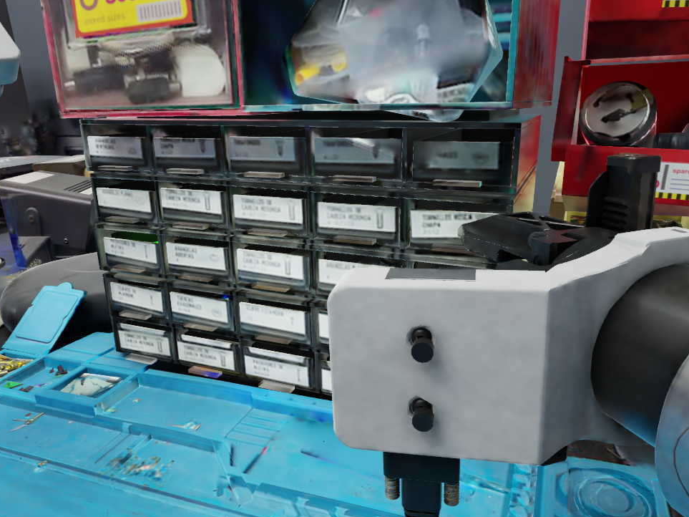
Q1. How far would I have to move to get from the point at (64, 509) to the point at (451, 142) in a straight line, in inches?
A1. About 9.9 inches.

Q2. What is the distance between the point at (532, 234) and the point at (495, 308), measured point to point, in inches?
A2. About 2.5 inches.

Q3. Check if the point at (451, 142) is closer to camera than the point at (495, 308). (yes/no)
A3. No.

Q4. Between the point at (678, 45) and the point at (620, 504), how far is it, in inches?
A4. About 9.7 inches.

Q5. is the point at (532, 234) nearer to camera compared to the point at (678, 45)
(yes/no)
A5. Yes.

